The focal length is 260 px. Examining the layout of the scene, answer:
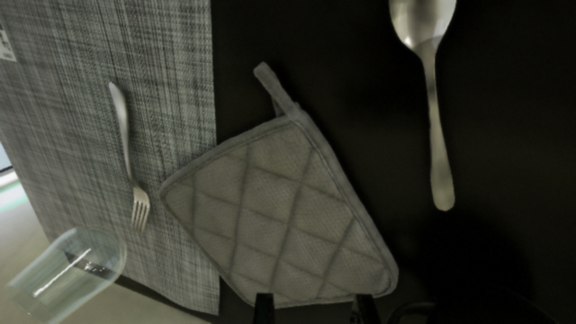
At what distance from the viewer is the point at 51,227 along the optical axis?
42.6cm

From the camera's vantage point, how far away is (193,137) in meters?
0.254

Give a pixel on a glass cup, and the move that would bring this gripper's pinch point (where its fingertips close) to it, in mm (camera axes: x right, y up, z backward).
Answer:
(68,256), offset (-267, -48, -195)

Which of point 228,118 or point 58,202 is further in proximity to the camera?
point 58,202

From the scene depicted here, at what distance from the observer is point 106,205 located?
13.92 inches

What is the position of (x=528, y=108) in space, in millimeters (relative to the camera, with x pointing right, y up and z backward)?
(149, 33, -163)

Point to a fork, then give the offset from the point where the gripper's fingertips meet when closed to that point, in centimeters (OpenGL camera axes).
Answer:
(138, 189), offset (-18.7, 3.0, -19.7)

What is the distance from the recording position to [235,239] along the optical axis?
0.970 ft

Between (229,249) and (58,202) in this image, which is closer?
(229,249)

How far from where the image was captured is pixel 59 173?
1.154 ft

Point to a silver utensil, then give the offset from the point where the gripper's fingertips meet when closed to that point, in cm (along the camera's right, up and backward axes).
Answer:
(409, 17), offset (6.2, 14.8, -4.4)

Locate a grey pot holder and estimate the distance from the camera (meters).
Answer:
(273, 223), 0.263 meters

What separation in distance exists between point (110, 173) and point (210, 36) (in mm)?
223

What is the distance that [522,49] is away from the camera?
0.151m

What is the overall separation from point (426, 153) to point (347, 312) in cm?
21.4

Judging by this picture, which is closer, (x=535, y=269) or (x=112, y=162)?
(x=535, y=269)

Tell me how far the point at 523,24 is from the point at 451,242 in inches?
6.41

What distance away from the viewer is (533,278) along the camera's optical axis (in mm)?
215

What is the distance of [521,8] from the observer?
0.143m

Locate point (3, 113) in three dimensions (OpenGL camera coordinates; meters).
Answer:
(-0.355, 0.060, -0.329)

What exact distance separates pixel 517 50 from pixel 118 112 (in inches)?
12.57
